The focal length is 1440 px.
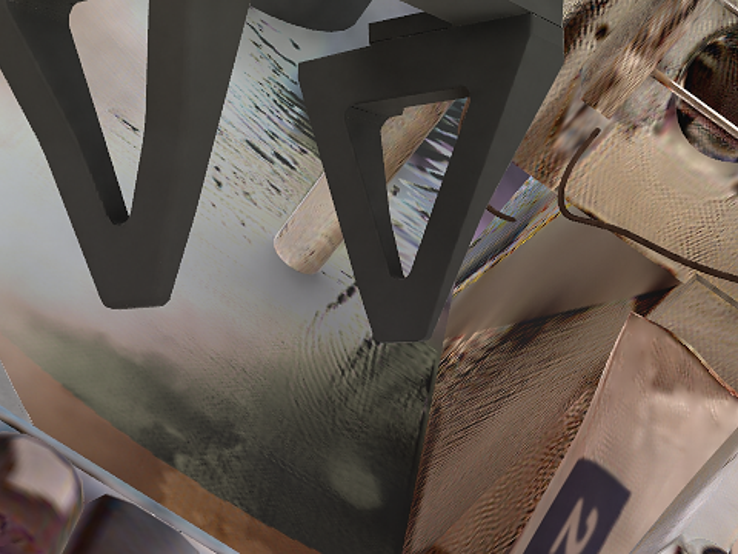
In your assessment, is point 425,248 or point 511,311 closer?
point 425,248

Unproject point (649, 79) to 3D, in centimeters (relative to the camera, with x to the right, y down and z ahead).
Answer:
(26.4, -18.6, 135.8)

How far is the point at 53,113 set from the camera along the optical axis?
26.7cm

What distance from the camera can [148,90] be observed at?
0.253m

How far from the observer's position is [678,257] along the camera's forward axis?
4.376 ft

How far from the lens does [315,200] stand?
2098mm

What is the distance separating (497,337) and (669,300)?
471mm

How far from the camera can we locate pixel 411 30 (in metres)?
0.348

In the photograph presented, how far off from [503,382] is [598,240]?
210mm

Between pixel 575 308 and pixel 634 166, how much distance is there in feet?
1.106

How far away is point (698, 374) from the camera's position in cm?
139.4

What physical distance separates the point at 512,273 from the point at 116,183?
1781mm

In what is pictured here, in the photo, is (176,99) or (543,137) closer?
(176,99)

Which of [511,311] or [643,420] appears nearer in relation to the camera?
[643,420]

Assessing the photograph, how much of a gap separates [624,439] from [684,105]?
320 millimetres

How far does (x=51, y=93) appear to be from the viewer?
10.47 inches

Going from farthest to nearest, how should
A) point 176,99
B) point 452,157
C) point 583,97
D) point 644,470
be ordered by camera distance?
point 644,470
point 583,97
point 452,157
point 176,99

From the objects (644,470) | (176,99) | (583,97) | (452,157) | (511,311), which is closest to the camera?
(176,99)

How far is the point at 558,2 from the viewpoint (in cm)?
34.4

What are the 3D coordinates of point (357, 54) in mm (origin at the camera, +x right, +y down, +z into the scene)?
(-3, -55, 357)

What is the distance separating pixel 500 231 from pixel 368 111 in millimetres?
1874

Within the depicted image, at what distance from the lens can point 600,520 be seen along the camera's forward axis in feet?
4.528

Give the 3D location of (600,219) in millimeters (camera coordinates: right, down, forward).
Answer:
(231, -58, 1440)
